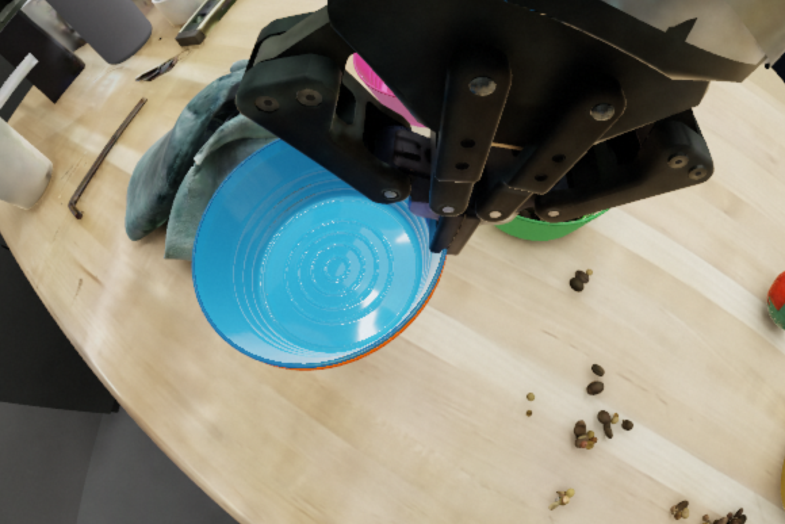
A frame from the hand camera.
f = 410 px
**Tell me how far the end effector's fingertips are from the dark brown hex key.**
approximately 44.1 cm

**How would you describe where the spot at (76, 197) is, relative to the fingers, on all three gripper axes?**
left by 37.3 cm, up by 15.1 cm, forward by 19.5 cm

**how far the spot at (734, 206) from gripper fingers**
approximately 27.7 cm

